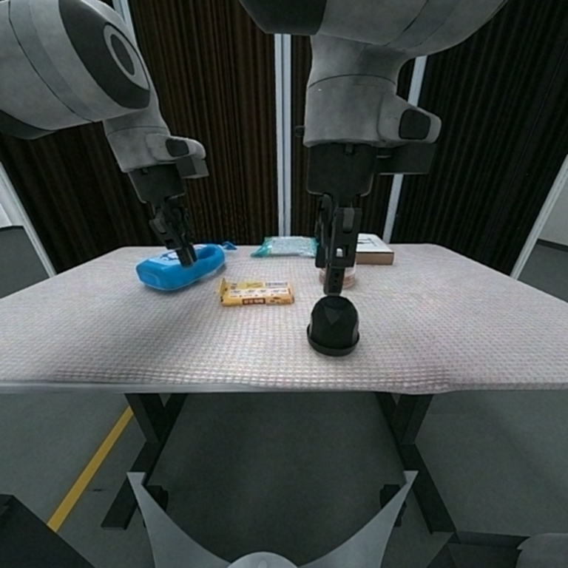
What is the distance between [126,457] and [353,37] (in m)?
1.211

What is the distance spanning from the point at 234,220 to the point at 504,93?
105.6 centimetres

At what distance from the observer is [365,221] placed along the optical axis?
1.044 metres

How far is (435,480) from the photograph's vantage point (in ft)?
2.418

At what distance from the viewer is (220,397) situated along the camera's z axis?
1.025m

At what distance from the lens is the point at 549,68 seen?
663mm

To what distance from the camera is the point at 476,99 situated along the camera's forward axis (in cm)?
76.3

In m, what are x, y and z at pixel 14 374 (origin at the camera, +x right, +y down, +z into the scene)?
(-0.368, 0.124, 0.301)

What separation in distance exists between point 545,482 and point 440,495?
0.367 m

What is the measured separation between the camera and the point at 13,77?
21.2cm

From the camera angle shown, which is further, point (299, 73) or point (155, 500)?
point (299, 73)

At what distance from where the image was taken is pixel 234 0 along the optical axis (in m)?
0.709

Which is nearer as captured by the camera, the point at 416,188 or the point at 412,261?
the point at 412,261

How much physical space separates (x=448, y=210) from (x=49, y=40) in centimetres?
115.1

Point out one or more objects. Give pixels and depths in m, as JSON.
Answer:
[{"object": "yellow box", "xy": [237, 290], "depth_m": 0.475}, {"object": "black dice cup base tray", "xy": [314, 345], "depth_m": 0.324}, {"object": "blue pump bottle", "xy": [164, 265], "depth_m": 0.498}]

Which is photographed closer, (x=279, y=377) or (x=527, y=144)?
(x=279, y=377)

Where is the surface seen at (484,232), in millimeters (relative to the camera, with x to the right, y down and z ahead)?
(800, -205, 881)

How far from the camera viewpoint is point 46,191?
2.657 feet
